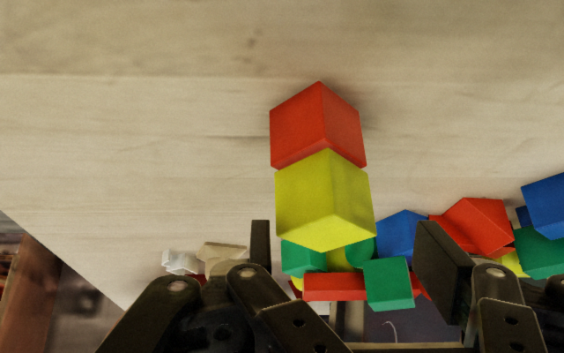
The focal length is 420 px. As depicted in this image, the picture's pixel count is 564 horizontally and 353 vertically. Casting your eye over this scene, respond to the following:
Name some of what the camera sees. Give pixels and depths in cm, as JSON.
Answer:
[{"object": "white plastic fitting", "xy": [172, 260], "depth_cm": 35.7}, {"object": "yellow cube", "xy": [337, 207], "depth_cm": 15.3}, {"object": "red wedge block", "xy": [485, 219], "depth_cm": 27.5}, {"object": "red cube block", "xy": [297, 129], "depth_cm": 17.3}, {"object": "red plank", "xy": [339, 289], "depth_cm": 31.1}, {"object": "green block", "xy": [397, 289], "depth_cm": 27.6}]

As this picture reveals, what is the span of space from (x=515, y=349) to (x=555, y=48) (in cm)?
12.9

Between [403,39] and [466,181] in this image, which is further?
[466,181]

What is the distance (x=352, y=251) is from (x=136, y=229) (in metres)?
0.16

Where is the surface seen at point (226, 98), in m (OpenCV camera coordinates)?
(-0.024, -0.034, 0.184)

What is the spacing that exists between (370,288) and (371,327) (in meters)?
0.07

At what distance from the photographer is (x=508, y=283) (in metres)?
0.12

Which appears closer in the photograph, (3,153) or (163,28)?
(163,28)

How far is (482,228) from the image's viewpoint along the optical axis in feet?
0.92

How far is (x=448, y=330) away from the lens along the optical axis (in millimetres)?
339

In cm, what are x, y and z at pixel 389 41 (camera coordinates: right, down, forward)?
(4.0, -5.0, 15.9)

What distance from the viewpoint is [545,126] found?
21.1cm

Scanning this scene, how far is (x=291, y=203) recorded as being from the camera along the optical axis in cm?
16.7

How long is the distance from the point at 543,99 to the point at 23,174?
26.7 centimetres

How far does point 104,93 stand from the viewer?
179mm

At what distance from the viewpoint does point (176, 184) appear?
0.824 ft

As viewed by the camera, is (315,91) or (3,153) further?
(3,153)

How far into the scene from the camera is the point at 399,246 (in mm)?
286
